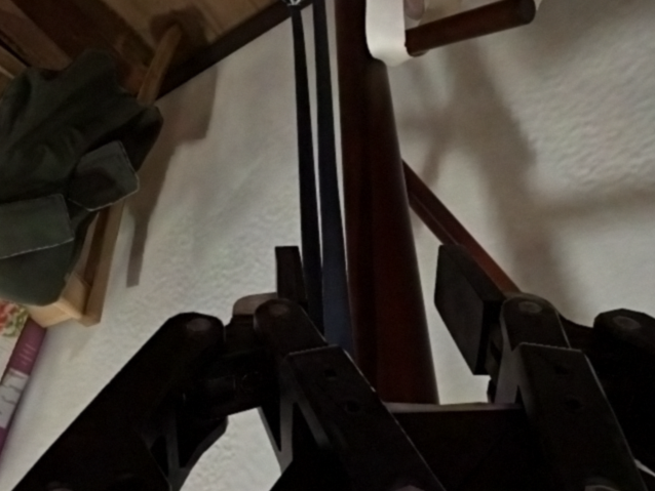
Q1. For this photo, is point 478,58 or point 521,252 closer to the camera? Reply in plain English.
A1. In the comparison between point 478,58 and point 521,252, the closer to the camera is point 521,252.

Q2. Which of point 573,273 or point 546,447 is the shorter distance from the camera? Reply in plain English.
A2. The nearer to the camera, of point 573,273 and point 546,447, is point 546,447.

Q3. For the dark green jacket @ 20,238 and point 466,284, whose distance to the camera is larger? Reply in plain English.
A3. Depth comparison of the dark green jacket @ 20,238 and point 466,284: the farther is the dark green jacket @ 20,238.

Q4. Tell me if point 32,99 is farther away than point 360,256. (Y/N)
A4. Y

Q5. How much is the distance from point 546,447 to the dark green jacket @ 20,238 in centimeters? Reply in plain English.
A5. A straight line from point 546,447 to the dark green jacket @ 20,238 would be 66.8 centimeters long.

